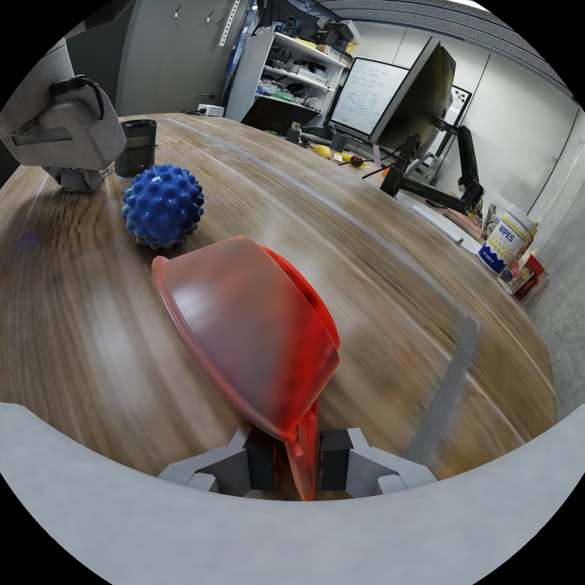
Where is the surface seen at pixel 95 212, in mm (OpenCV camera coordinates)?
(-192, -78, 165)

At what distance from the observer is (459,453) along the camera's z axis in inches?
4.07

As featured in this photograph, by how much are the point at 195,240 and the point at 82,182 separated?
18.5 cm

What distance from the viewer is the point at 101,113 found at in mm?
99

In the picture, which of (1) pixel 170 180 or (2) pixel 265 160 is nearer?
(1) pixel 170 180

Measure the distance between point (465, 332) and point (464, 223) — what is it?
33.39 inches

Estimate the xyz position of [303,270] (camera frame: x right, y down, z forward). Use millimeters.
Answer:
(9, -17, 186)

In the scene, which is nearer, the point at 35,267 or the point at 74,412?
the point at 74,412

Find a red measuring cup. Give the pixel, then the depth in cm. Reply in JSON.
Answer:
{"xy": [283, 320], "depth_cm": 5.6}

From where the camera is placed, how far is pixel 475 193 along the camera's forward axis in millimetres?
470

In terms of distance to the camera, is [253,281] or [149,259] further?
[149,259]

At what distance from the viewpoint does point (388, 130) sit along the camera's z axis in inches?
19.31

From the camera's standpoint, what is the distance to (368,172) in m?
0.84

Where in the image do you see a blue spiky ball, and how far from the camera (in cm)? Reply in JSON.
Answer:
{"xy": [159, 205], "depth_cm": 12.0}

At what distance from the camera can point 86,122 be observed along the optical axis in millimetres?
94

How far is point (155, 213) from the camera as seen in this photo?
0.403ft

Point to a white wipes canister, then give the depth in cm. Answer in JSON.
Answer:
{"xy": [520, 227], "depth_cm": 43.2}

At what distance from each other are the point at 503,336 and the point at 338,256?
0.834 ft

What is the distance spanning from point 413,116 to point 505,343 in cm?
61.7

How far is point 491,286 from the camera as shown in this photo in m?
0.33
